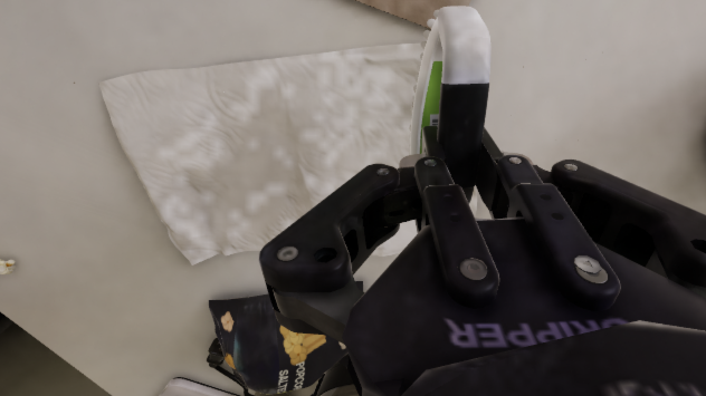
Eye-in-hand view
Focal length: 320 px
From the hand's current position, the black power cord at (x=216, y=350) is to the left.
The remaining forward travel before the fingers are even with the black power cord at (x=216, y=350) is seventy-six millimetres.
